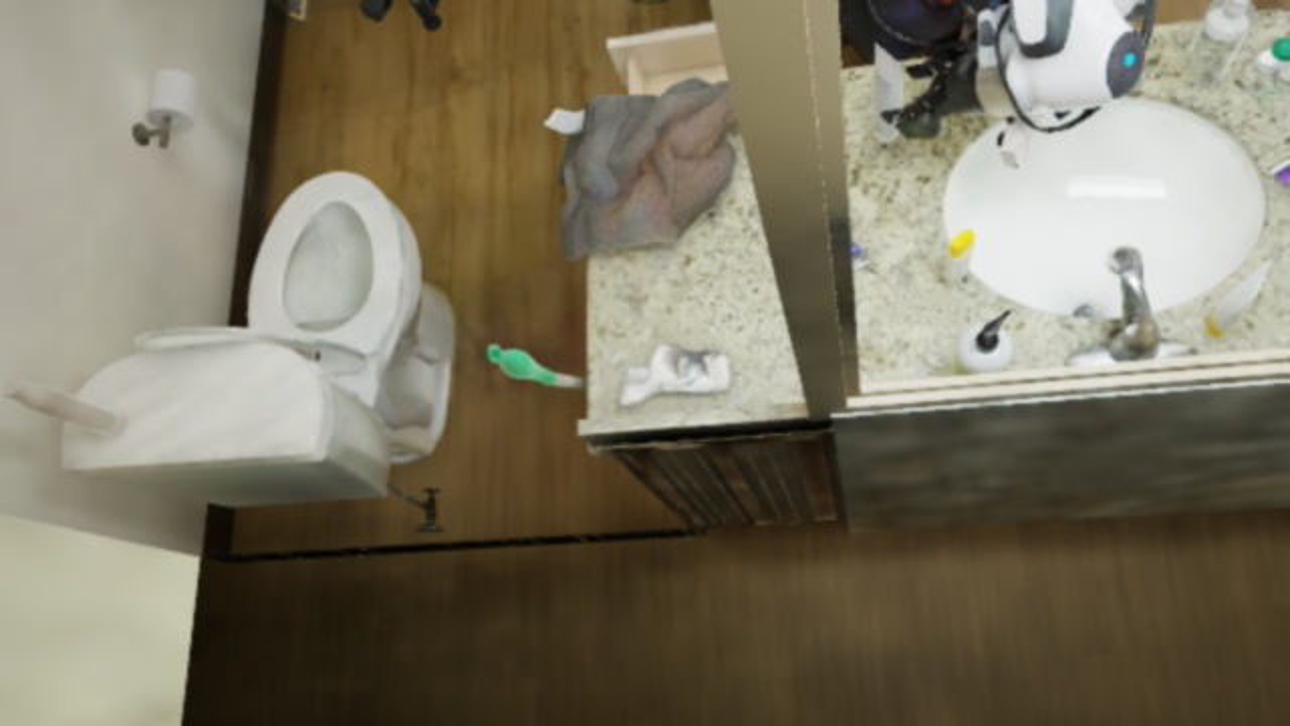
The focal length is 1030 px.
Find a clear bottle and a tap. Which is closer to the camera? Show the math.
Clear bottle: at (1206, 59), depth: about 139.2 cm
Tap: at (1145, 331), depth: about 125.5 cm
Depths: 125.5 < 139.2
Closer: tap
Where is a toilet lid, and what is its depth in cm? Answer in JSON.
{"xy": [357, 361], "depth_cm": 195.5}
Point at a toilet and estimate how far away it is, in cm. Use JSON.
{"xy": [385, 251], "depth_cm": 213.1}
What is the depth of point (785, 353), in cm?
145.2
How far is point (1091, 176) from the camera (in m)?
1.56
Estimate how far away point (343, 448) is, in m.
1.72
